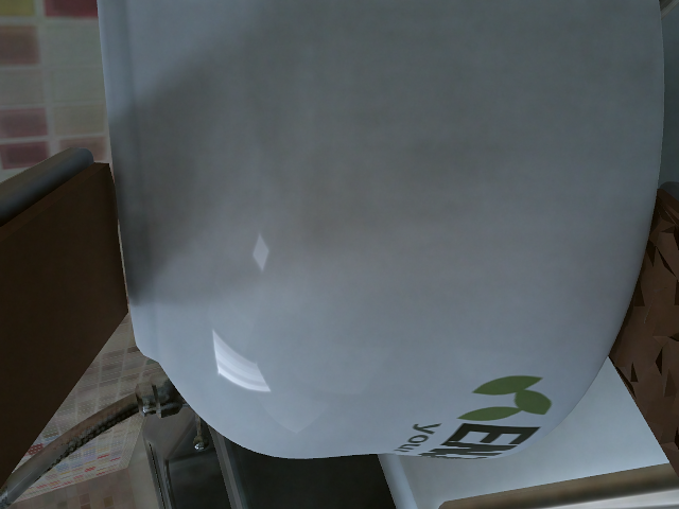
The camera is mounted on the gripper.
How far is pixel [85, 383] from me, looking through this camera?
69.4 cm
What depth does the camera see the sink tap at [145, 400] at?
54.2 cm
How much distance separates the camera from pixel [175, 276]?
8.2 cm
